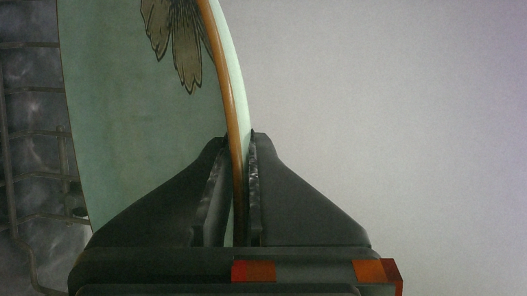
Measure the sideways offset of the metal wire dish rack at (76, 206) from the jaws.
left by 11.7 centimeters
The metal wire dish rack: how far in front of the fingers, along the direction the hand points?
about 19.4 centimeters
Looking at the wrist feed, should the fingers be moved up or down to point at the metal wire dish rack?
down
